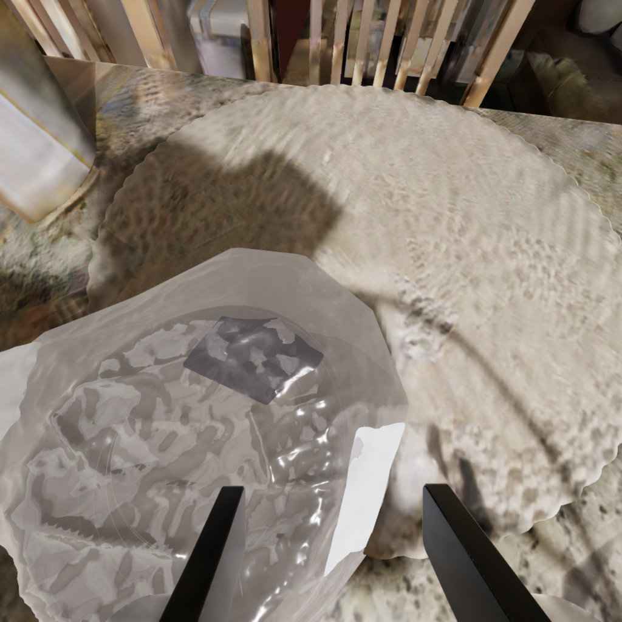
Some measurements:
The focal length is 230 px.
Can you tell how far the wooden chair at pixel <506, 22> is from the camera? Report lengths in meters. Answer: 0.367 m
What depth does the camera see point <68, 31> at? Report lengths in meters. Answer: 0.341 m
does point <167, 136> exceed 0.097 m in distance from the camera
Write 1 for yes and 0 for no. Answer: 1
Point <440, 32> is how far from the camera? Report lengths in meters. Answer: 0.405 m
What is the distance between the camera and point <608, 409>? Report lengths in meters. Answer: 0.120 m
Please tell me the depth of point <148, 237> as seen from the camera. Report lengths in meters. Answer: 0.158 m
